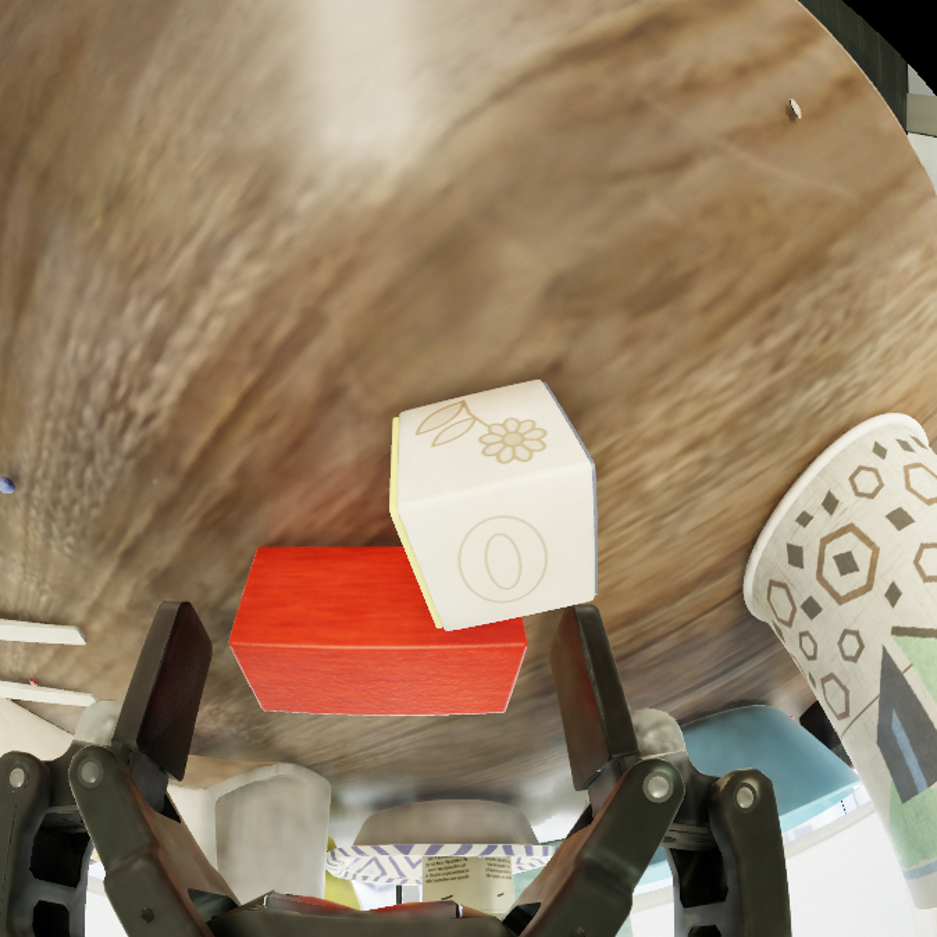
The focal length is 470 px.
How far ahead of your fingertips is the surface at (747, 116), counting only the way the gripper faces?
About 7 mm, forward only.

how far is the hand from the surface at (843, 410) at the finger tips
That's about 132 mm.

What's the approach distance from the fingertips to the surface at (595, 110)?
Roughly 7 mm ahead of the tips.

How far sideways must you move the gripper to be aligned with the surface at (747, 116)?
Looks like 68 mm right.

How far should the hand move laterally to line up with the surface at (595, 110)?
Around 37 mm right.

